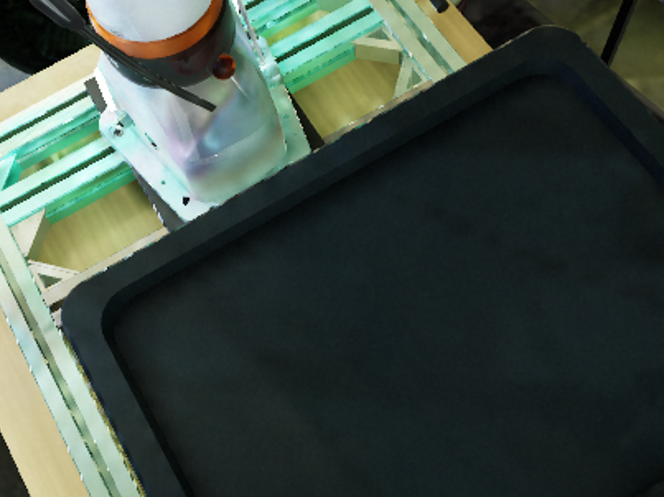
From where this photo was taken, how far away is the black container at (383, 427) (millimetres)? Just the number. 698
What's the distance to the spot at (514, 94) from the camera position (millimetres)? Just the number. 805
For the spot at (122, 92) and the spot at (465, 252), which is farther from the camera? spot at (122, 92)
